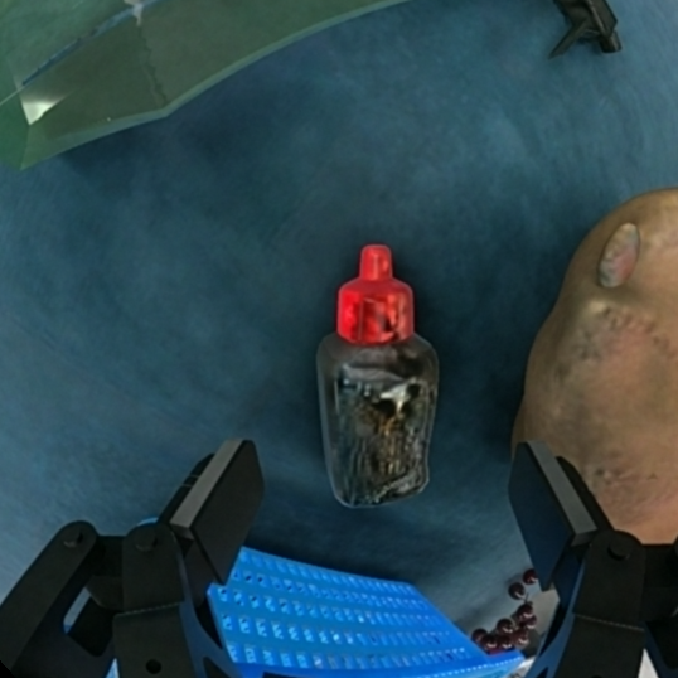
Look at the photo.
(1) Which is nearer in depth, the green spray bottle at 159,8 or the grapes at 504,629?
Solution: The green spray bottle, it seems.
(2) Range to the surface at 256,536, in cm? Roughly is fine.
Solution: Around 18 cm.
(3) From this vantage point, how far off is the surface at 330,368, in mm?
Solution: Roughly 129 mm from the viewpoint.
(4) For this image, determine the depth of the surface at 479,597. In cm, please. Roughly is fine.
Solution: 28 cm from the camera.
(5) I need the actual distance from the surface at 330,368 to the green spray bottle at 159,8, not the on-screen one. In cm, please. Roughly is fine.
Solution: Around 12 cm.
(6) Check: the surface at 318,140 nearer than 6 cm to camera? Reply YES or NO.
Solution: NO.
